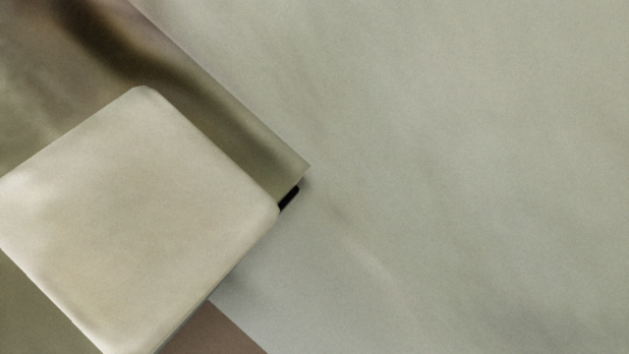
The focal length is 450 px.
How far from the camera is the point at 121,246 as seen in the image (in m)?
0.193

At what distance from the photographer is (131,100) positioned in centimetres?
22.4

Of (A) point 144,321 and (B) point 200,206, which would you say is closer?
(A) point 144,321

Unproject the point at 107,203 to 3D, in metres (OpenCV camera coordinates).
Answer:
(-0.092, 0.012, 0.198)

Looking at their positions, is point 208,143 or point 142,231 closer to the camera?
point 142,231

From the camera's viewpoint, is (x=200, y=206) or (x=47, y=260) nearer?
(x=47, y=260)

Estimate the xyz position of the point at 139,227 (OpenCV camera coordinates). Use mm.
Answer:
(-78, 22, 198)

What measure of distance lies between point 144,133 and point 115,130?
1.3 centimetres

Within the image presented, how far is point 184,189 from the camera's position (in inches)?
8.31

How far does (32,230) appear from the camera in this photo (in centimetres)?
18.5

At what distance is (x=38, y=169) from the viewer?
197mm

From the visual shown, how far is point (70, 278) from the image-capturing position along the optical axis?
18.3 cm

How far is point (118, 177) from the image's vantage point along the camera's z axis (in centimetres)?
20.5

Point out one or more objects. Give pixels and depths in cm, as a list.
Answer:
- small off-white block [146,174]: 20.9 cm

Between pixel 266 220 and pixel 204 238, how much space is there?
3.0cm

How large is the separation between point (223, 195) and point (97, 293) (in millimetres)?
68

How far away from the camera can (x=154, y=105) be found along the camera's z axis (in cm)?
22.7
